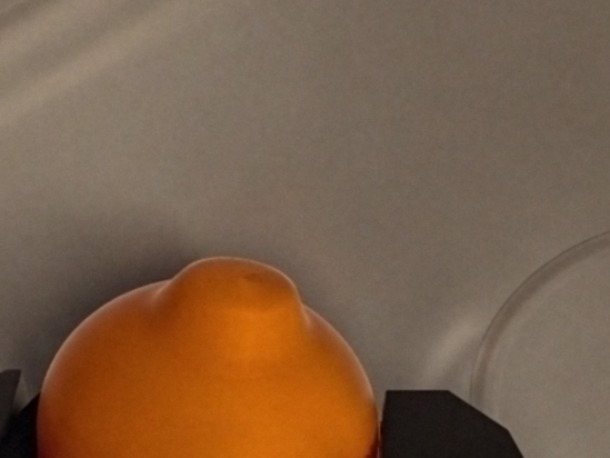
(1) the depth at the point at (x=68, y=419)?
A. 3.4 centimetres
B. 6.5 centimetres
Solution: B. 6.5 centimetres
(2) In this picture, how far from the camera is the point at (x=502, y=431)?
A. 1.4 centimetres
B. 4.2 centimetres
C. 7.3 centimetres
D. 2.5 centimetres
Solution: C. 7.3 centimetres
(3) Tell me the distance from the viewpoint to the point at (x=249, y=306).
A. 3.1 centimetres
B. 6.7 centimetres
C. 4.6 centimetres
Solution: B. 6.7 centimetres
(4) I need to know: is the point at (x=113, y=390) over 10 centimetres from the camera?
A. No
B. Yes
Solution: A. No
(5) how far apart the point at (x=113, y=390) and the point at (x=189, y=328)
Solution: 0.8 centimetres
